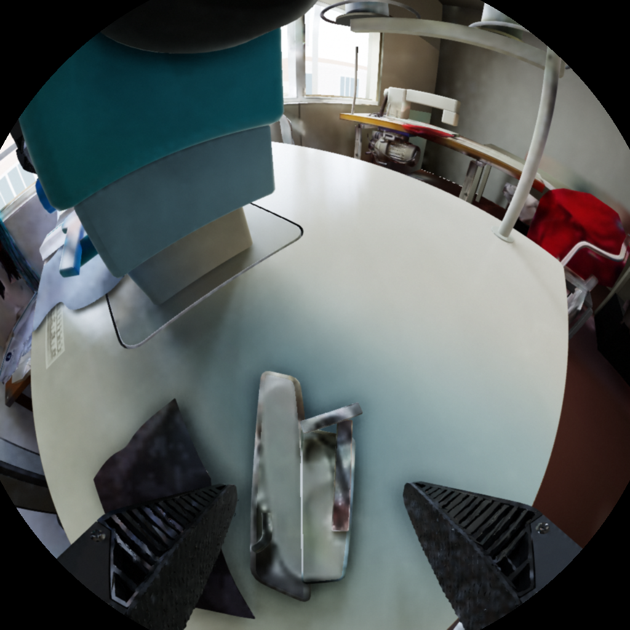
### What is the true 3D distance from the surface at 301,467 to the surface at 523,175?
Roughly 32.4cm.

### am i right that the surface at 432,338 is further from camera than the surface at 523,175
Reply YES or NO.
NO.

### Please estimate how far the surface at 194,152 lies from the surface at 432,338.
Roughly 16.3cm.

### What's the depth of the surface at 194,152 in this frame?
Roughly 8.0cm.

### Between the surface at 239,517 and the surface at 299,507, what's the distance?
Roughly 3.1cm.

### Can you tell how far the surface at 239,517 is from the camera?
Roughly 8.1cm.

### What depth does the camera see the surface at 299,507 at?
Roughly 7.9cm.

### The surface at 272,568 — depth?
Roughly 6.0cm.

